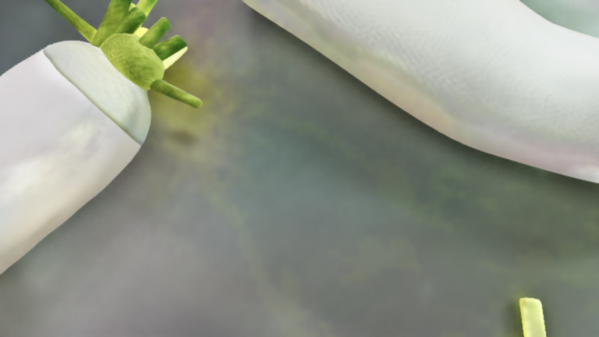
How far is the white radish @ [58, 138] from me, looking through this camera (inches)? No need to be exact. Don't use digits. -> Nine inches
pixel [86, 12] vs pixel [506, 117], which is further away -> Pixel [86, 12]
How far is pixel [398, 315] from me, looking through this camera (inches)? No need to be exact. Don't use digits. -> Eleven inches
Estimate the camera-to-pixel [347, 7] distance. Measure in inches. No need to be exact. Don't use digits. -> Ten inches
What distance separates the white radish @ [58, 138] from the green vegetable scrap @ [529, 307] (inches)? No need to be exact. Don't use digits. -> Eight inches
